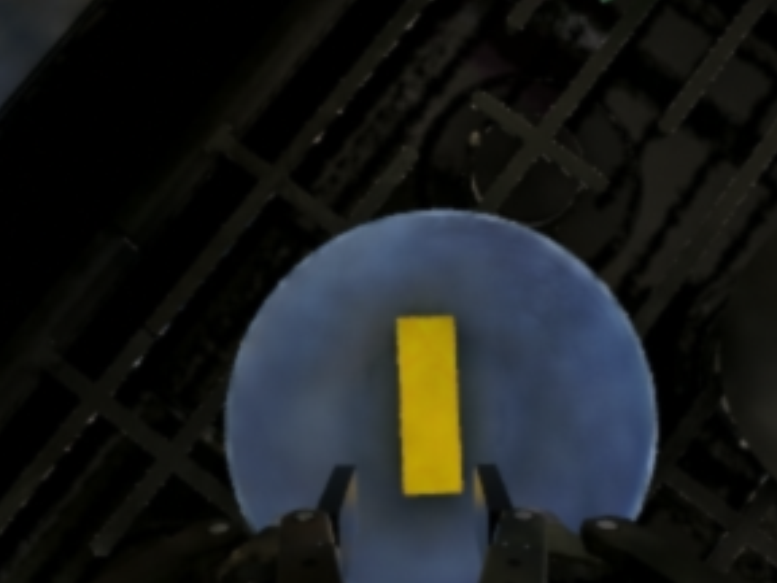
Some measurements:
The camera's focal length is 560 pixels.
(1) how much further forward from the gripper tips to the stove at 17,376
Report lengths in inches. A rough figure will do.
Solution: 5 inches
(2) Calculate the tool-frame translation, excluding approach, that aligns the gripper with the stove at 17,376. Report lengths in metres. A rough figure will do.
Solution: 0.21 metres to the left, 0.02 metres up
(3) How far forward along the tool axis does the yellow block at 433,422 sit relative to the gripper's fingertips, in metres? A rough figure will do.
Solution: 0.08 metres
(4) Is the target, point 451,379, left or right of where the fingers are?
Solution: right
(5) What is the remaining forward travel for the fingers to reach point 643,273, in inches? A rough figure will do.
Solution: 7 inches
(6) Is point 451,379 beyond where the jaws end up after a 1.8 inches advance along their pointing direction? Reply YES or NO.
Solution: YES
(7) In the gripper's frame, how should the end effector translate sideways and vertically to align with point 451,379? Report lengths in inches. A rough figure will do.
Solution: 1 inch to the right, 1 inch up
